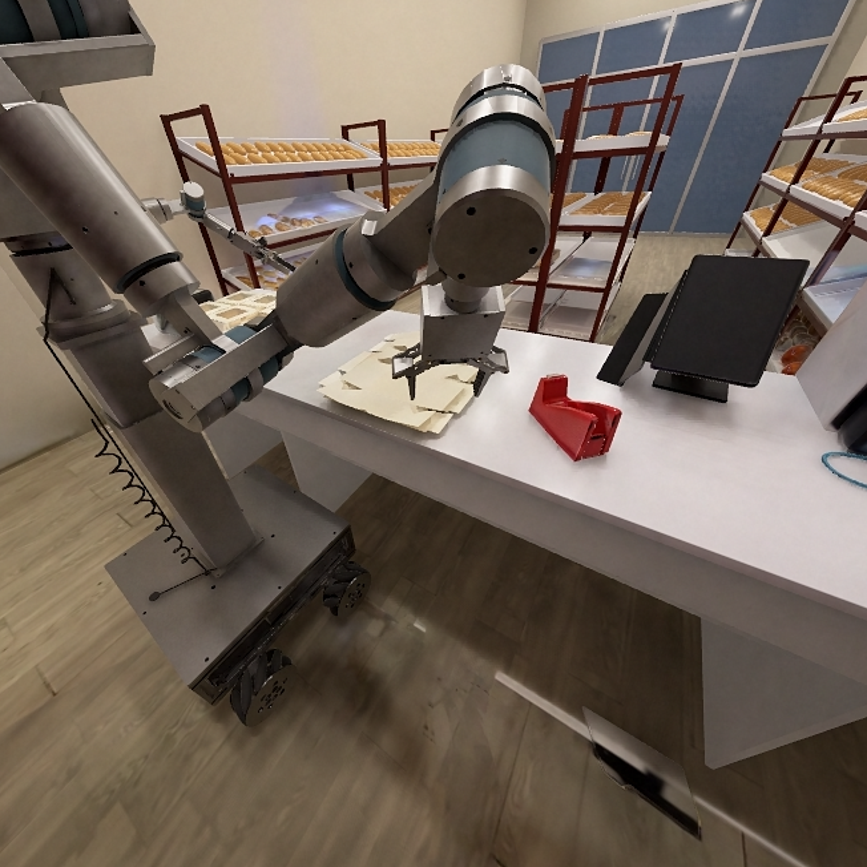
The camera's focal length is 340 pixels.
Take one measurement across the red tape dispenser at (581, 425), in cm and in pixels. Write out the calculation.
True span ≈ 16.9 cm
Opposite edges: (534, 396), (611, 444)
Span in pixels = √((611 − 534)² + (444 − 396)²) = 91 px
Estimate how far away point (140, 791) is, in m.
0.924
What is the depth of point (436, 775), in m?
0.915
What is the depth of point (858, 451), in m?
0.583
